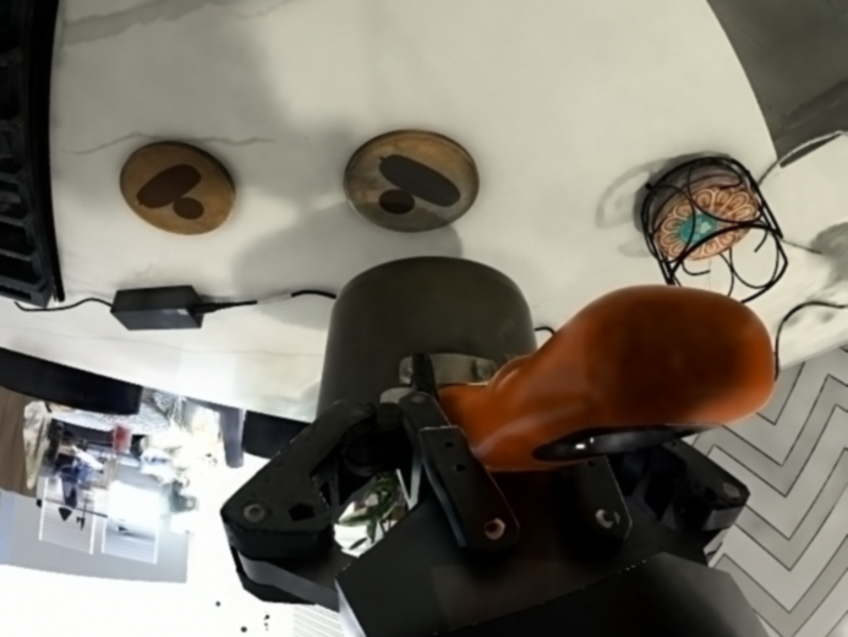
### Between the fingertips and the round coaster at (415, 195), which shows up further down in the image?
the fingertips

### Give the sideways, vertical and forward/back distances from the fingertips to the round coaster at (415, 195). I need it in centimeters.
left by 0.9 centimetres, up by 6.9 centimetres and forward by 17.0 centimetres

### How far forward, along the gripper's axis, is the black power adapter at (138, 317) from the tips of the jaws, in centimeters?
around 25.6 centimetres

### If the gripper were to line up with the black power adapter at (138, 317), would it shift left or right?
left

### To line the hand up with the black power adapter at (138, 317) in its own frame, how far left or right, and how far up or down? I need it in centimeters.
left by 31.6 centimetres and down by 5.2 centimetres

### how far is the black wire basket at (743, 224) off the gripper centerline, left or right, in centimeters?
right by 20.2 centimetres

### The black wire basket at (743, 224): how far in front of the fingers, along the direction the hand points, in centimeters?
around 5.6 centimetres

